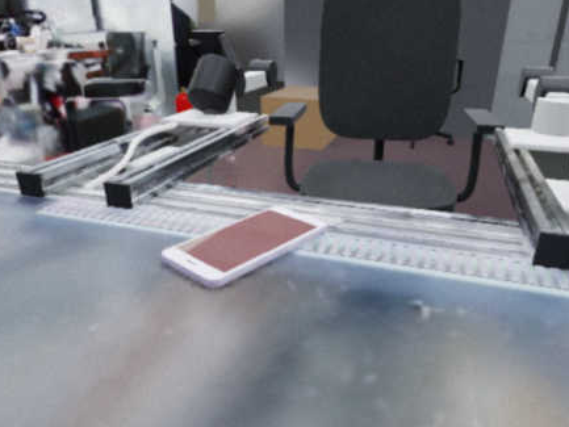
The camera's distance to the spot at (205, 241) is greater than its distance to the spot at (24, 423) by 164 millimetres.
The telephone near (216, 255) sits 359 millimetres from the camera.
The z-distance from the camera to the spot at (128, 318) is 297 millimetres.
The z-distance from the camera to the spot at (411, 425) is 214 millimetres.
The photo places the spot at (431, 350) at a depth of 264 millimetres.
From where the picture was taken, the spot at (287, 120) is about 1300 millimetres away.
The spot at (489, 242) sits 398 millimetres from the camera.
